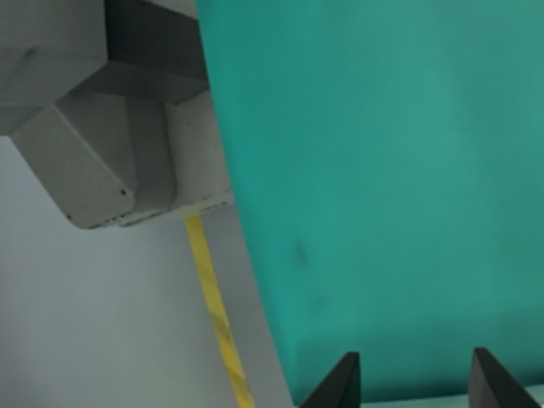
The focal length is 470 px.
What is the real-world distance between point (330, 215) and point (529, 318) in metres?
0.093

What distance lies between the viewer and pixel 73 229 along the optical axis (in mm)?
1483

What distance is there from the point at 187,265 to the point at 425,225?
108.6 centimetres

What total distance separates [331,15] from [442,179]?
86 millimetres

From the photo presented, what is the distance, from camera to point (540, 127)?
15.3 cm

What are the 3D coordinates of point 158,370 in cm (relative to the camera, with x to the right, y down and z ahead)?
(-34.8, 47.6, 131.9)

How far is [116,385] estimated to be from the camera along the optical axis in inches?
56.87

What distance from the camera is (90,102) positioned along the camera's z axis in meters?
0.778

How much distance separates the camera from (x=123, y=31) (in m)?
0.633

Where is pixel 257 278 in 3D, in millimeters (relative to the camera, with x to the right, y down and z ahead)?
(-7, 35, 223)

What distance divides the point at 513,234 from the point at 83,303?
1.546m

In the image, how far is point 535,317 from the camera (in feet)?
0.516

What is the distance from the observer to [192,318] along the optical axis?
1.223 metres

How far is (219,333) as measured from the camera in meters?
1.178

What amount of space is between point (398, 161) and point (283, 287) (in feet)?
0.258

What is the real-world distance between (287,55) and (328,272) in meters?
0.098

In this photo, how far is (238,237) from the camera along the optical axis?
1.122 meters

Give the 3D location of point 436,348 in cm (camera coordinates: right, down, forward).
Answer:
(6.6, 6.0, 17.9)
